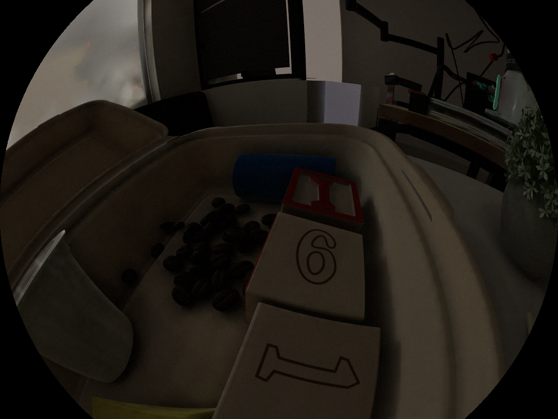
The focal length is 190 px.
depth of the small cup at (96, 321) Approx. 3.4 cm.
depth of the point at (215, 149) Approx. 14.1 cm.
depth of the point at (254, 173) Approx. 10.9 cm.
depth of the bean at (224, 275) Approx. 7.4 cm.
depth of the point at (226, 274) Approx. 7.5 cm.
